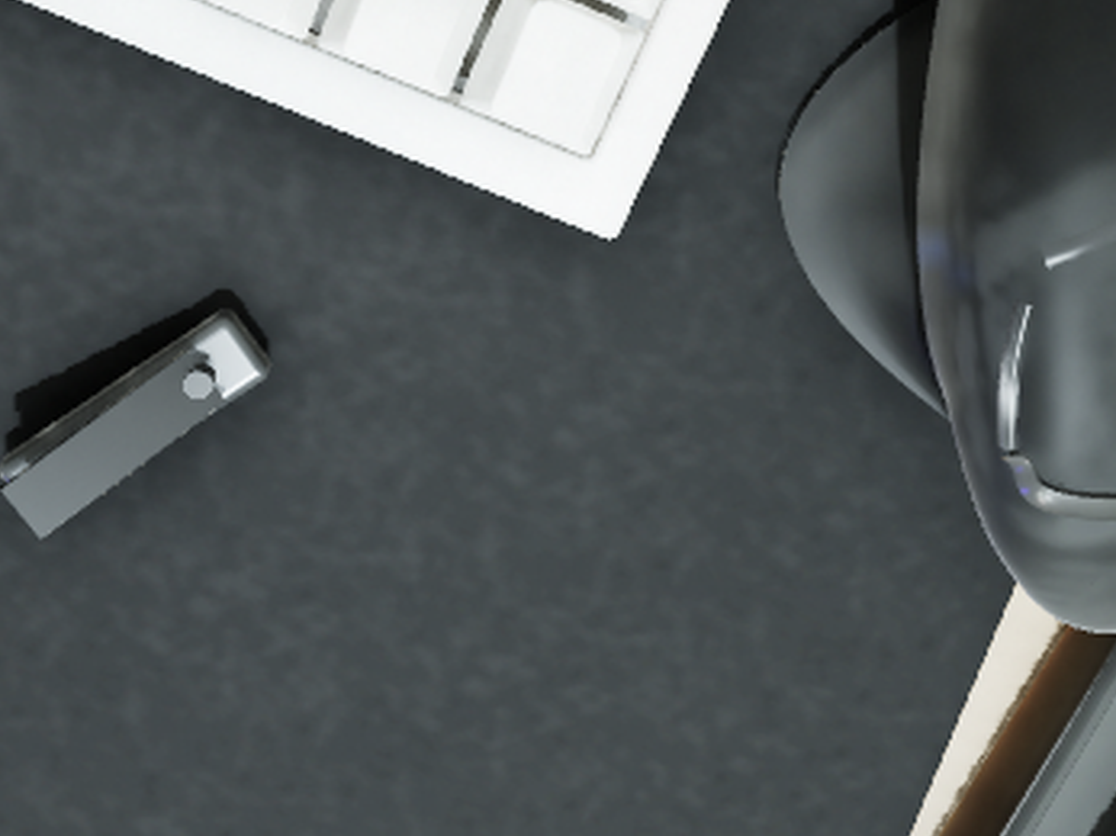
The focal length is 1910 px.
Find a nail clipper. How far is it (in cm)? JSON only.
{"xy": [78, 445], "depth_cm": 25.8}
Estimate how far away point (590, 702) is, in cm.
28.5
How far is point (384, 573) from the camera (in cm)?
27.9
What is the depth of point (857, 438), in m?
0.28
